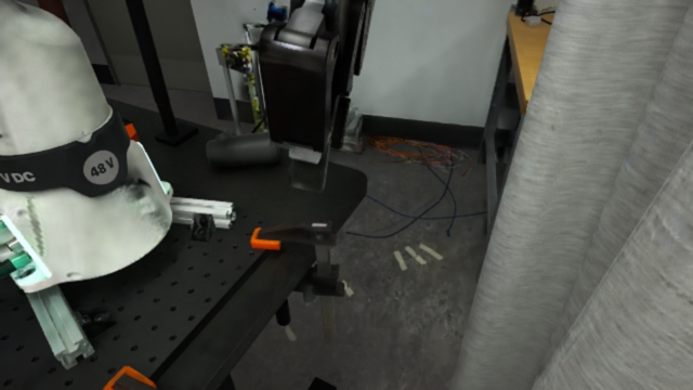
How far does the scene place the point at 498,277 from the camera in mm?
696

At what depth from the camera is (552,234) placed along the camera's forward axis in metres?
0.626

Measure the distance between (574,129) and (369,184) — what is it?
4.999ft

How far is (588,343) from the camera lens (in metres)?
0.300

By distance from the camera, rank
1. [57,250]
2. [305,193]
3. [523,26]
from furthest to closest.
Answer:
[523,26], [305,193], [57,250]

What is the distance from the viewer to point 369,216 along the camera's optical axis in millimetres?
1834

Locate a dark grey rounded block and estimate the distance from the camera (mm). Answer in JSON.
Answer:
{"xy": [251, 154], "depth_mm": 635}

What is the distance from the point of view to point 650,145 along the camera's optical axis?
39.0cm

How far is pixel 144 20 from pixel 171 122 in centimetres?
17.3

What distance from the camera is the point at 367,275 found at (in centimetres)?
156.1

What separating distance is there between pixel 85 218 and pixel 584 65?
555mm

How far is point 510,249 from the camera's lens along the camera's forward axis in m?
0.650

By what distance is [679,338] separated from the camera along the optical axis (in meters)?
0.233

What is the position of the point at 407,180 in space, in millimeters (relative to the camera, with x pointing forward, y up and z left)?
(2046, 76, -316)

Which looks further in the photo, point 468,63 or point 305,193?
point 468,63

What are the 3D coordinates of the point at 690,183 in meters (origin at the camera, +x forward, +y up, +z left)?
(0.212, 0.006, -0.184)

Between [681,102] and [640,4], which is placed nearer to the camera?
[681,102]

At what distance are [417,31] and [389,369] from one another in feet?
5.049
